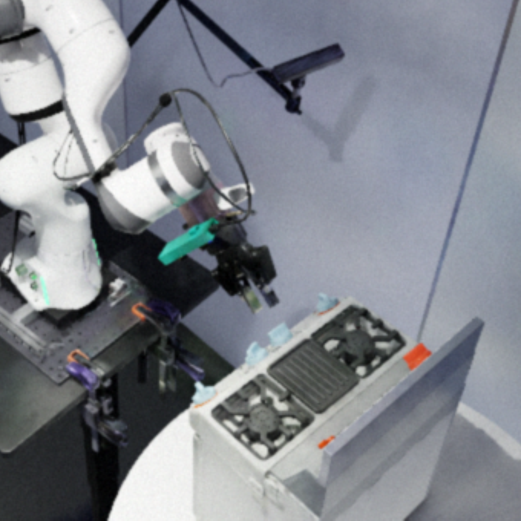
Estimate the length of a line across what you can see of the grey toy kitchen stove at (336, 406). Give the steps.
Real size ≈ 44.3 cm
Opposite edges: (190, 406), (457, 406)
Size in the image = 457 − 190 = 267 px
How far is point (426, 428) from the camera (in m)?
1.454
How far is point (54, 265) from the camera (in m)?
1.796
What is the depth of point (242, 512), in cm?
146.3
